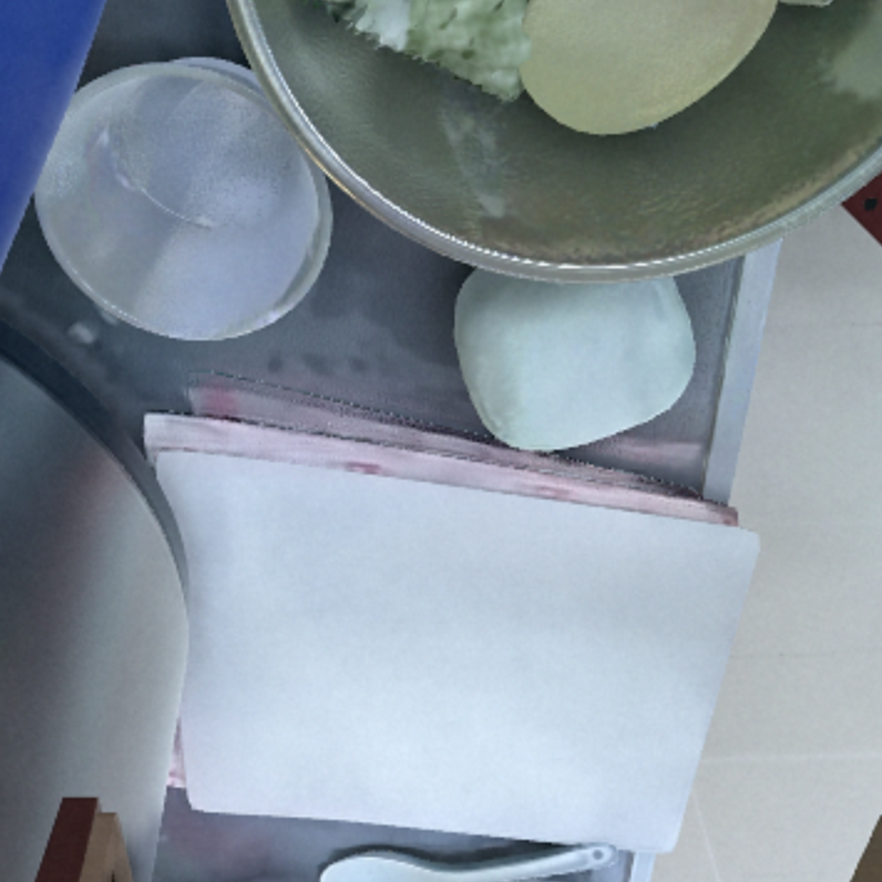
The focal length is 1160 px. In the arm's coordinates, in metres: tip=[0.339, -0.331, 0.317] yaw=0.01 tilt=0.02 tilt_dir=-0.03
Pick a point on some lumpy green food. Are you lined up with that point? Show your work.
Lumpy green food: at (458, 28)
Spot straight below the gripper: (398, 17)
Offset right in the image ≈ 0.019 m
Offset up in the image ≈ -0.003 m
Image right, in the arm's axes = (cos(yaw), sin(yaw)) = (cos(0.01), sin(0.01)) = (1.000, 0.010)
Image up, in the arm's axes = (-sin(yaw), cos(yaw)) = (-0.010, 1.000)
Move = offset right × image right + offset up × image up = 0.019 × (1.000, 0.010) + (-0.003) × (-0.010, 1.000) = (0.019, -0.003) m
New position = tip + move = (0.339, -0.331) + (0.019, -0.003) = (0.358, -0.334) m
Distance to move = √(0.019² + (-0.003)²) = 0.019 m
Lined up (within 0.02 m)? 0.019 < 0.02, so yes
